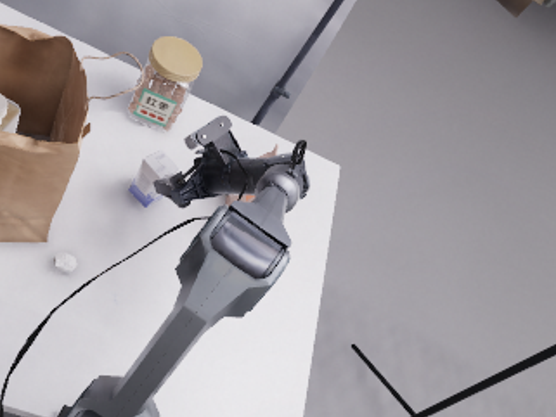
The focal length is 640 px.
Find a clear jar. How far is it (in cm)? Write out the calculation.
Location: (167, 70)
Edges: (149, 125), (183, 39)
Apparent size = √((183 − 149)² + (125 − 39)²) = 92 px
Actual size ≈ 17.5 cm
Distance = focal length × actual size / apparent size = 640 × 17.5 / 92 = 121.7 cm
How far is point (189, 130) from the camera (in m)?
1.28
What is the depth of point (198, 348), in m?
1.04
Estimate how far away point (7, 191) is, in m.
0.87
